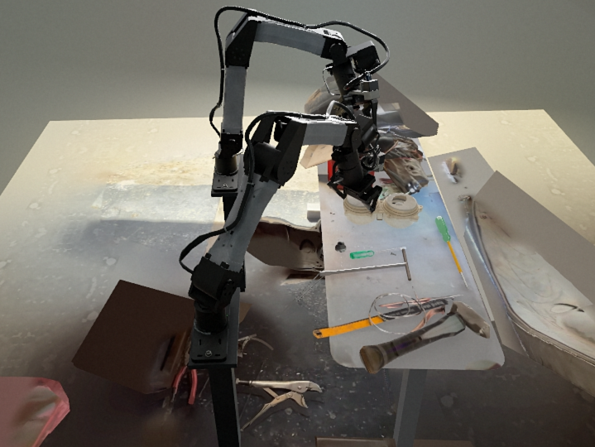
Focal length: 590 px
Determine the distance from the black handled hammer located at 448,328 to the locking pliers located at 275,388. -> About 0.62 m
Determine the distance from the yellow shafted screwdriver located at 440,225 to the dark brown slab located at 154,345. -> About 0.89 m
Determine the distance from the surface at 406,146 to the surface at 275,29. -> About 0.50 m
Determine the distance from the surface at 311,154 to the surface at 172,325. -> About 0.68 m
